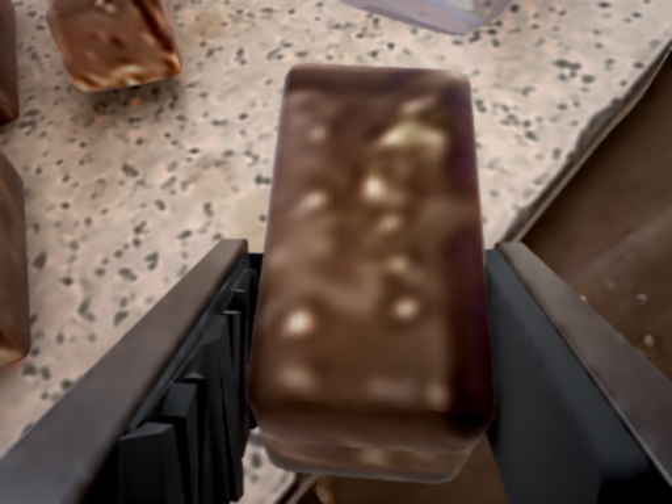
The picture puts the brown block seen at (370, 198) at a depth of 0.079 m.
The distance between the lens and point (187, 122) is 0.175 m.
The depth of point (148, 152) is 0.171 m.
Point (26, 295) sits 0.149 m from the camera.
